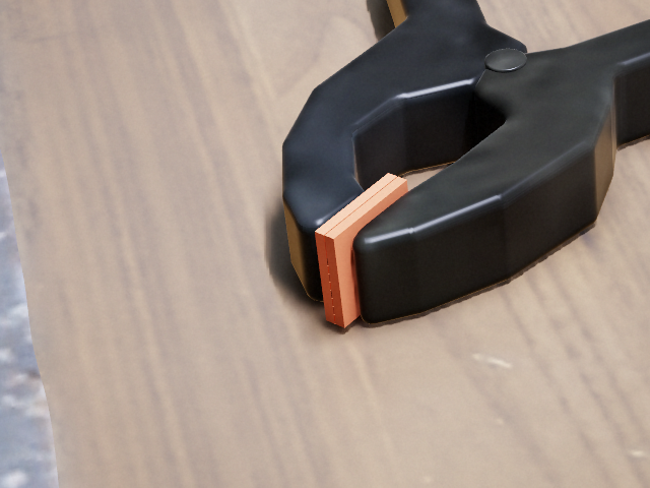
(1) Tell me which of the surface at (142, 93) and the big clip seen at (396, 260) sits nearer to the lens. Return JSON.
Solution: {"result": "big clip seen at (396, 260)"}
(2) So how far away from us is the surface at (157, 172) in this picture, in cm? Return JSON.
Solution: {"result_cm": 58.3}
(3) Is the surface at (163, 180) more distant from the camera than 31 centimetres? Return JSON.
Solution: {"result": true}
(4) How far would I have to move to get from the surface at (157, 172) to the big clip seen at (396, 260) in a straight line, in cm? Return JSON.
Solution: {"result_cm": 9.0}
(5) The surface at (612, 112) is less than 30 centimetres from camera, true? Return JSON.
Solution: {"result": false}
(6) The surface at (420, 352) to the surface at (142, 93), how far, in cm? Return JSON.
Solution: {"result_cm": 13.3}
(7) I want to know how far the surface at (91, 436) is from the camera. (Unit: cm) Return JSON.
Solution: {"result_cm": 50.5}
